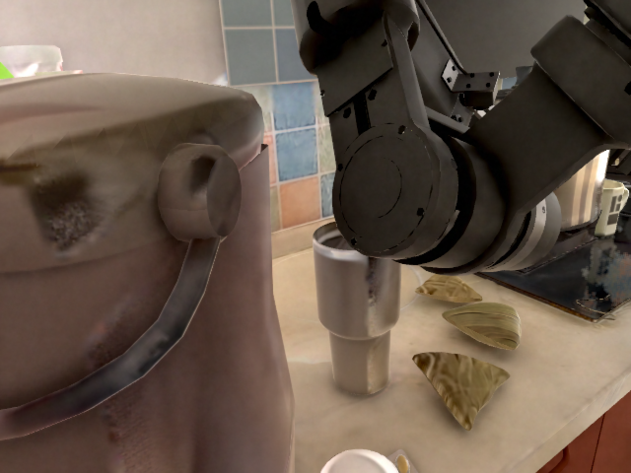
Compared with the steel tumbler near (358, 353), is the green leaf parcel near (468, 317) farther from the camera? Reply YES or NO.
YES.
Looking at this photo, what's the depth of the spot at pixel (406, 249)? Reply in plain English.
20.6cm.
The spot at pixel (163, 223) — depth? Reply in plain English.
Maybe 20.1cm.
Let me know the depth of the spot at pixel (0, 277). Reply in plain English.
Looks like 17.5cm.
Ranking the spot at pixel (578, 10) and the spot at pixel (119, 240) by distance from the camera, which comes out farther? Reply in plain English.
The spot at pixel (578, 10), it's more distant.
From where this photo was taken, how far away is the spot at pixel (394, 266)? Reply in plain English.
It's about 48.3cm away.
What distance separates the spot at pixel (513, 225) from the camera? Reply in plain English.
Maybe 23.0cm.
